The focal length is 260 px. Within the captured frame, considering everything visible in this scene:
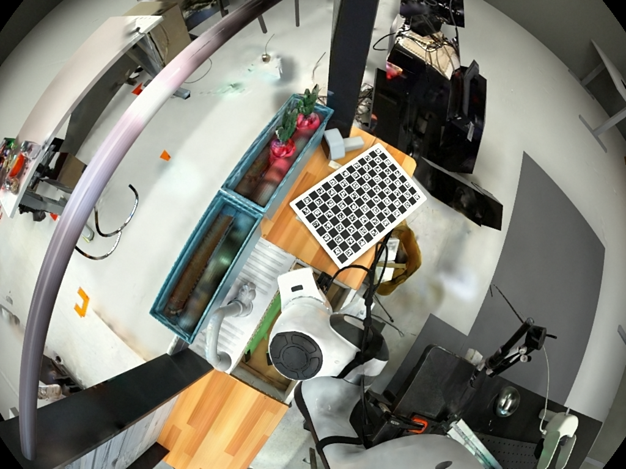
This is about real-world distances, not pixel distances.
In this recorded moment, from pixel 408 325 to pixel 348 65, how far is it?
1107 millimetres

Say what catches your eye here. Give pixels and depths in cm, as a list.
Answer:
- toy radish (305, 122): 48.3 cm
- light gray block (332, 141): 57.6 cm
- teal planter box (190, 272): 41.8 cm
- green towel (270, 313): 61.7 cm
- gray faucet (223, 360): 37.9 cm

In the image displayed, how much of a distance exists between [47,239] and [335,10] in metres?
2.088

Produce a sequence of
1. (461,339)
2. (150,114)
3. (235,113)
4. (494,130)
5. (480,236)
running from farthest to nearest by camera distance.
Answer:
(494,130) > (235,113) > (480,236) > (461,339) > (150,114)

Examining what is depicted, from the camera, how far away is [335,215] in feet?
1.992

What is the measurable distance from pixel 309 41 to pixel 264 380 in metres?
2.017

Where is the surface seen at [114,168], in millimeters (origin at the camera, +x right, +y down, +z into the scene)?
(-106, -35, 105)

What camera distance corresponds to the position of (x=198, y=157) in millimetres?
1261

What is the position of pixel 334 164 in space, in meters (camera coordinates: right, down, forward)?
(0.055, -0.181, 0.646)

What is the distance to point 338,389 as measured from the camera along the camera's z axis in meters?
0.316

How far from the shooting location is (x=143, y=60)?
107.4 cm

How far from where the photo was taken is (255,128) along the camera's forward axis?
4.300 feet

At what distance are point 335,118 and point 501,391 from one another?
0.786 meters

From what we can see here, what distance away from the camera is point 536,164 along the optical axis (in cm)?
138.6

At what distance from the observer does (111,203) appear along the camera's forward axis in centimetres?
118.4

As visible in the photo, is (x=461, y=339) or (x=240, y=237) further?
(x=461, y=339)

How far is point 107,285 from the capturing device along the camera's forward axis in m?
1.084

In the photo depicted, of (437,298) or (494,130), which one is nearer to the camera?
(437,298)
